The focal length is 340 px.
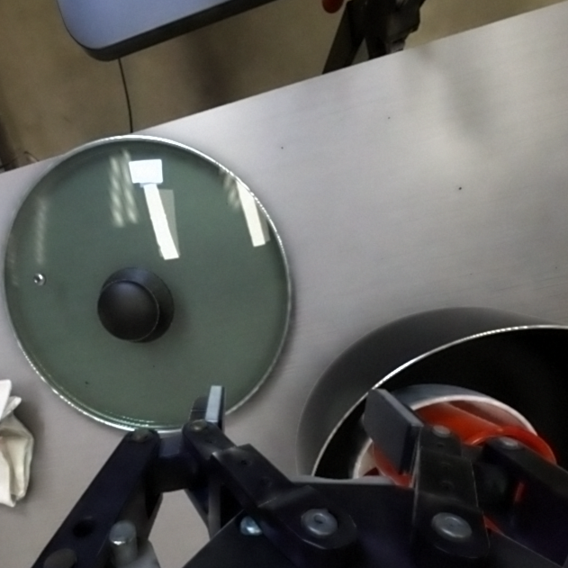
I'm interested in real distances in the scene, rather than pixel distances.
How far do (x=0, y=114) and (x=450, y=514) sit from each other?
1.495 m

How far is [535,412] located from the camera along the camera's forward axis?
1.061ft

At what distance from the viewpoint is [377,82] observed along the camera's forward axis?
0.294 metres

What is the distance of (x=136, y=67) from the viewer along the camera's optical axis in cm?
112.1

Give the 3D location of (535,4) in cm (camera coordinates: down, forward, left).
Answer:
(-68.9, 125.1, -62.5)

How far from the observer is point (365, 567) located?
5.8cm

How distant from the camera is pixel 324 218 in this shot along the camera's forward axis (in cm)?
29.6

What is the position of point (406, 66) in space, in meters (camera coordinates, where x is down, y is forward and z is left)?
(-0.137, 0.296, -0.073)

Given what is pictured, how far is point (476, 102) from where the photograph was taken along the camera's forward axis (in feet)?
0.997

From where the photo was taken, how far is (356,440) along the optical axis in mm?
246

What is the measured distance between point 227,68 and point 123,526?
4.204ft

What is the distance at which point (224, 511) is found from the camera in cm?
7.9

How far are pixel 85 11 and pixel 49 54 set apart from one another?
1.159 m

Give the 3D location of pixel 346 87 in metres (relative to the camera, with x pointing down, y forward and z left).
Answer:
(-0.127, 0.292, -0.033)

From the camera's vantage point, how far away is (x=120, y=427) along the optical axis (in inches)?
10.73

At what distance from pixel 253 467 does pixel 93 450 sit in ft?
1.008
